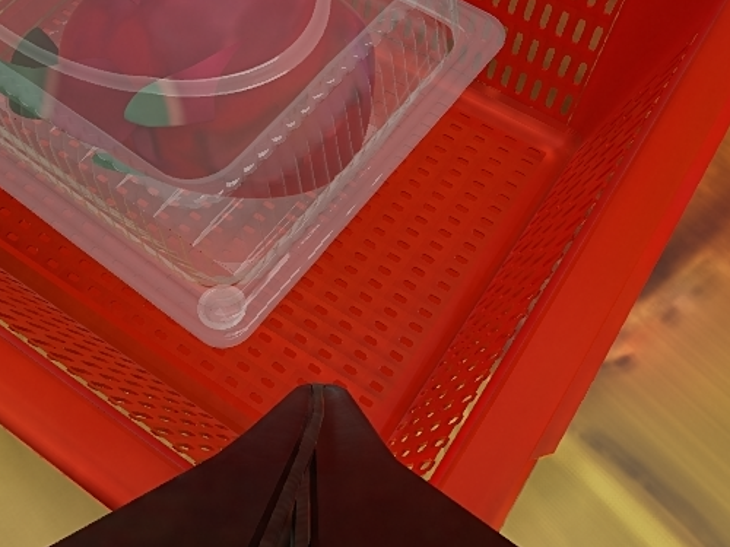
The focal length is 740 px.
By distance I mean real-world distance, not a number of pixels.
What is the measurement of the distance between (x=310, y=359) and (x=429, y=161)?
0.107m

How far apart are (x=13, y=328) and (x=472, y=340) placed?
0.133 metres

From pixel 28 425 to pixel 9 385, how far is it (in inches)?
0.44

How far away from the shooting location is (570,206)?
23.5cm

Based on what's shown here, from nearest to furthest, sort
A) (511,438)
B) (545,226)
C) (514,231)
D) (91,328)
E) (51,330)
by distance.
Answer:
(511,438)
(51,330)
(545,226)
(91,328)
(514,231)

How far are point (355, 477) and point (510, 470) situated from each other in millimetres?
106

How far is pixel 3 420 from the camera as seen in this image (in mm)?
167

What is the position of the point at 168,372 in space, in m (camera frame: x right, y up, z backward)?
(-0.072, -0.036, -0.271)

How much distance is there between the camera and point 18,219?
11.83 inches

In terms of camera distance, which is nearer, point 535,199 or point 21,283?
point 21,283

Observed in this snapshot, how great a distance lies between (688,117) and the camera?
0.674ft

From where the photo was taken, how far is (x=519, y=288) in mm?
222

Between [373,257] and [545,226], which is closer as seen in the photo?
[545,226]

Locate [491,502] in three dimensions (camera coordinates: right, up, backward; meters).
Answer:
(0.027, -0.049, -0.160)

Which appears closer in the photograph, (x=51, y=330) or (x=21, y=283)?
(x=51, y=330)

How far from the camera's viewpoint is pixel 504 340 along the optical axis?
0.192 meters

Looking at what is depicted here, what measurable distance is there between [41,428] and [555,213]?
0.559ft

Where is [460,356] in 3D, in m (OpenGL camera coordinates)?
(0.030, -0.026, -0.235)

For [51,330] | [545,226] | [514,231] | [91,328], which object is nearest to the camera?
[51,330]

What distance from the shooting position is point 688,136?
0.203 m

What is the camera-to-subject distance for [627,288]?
0.183m

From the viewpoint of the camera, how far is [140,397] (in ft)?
0.685
